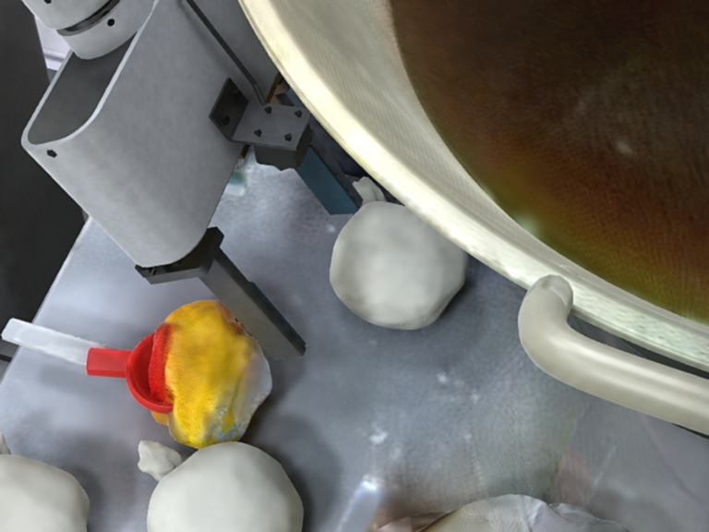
I'm trying to figure out if the spot at pixel 483,199 or the spot at pixel 628,24 is closer to the camera. Which?
spot at pixel 483,199
What's the length of the vector from the spot at pixel 628,24 to the spot at pixel 148,56? Use meters. Round it. Just the number.
0.23
How far away does the spot at pixel 10,201 sit from the point where this was shot? Use meters. Round it. Just the number.
1.46
What's the depth to the spot at pixel 546,25? Use meters. Round it. Just the number.
0.77
What's the z-distance of the spot at pixel 525,4 from the camera? Use meters. Round it. Just the number.
0.78
